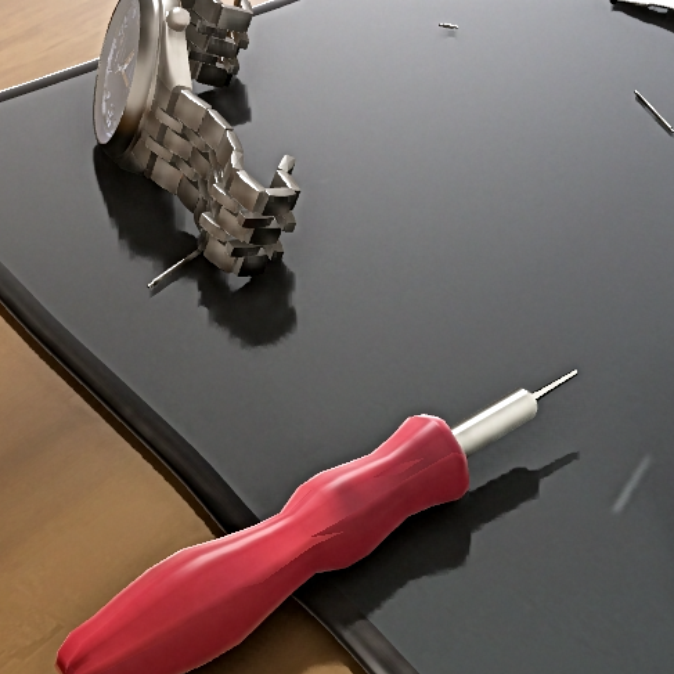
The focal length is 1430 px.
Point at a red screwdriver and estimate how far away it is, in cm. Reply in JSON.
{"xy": [181, 624], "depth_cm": 20.6}
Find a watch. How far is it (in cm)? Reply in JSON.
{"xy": [151, 110], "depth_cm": 29.5}
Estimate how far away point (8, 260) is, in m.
0.292
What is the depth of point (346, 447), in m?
0.250
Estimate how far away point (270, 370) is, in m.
0.265
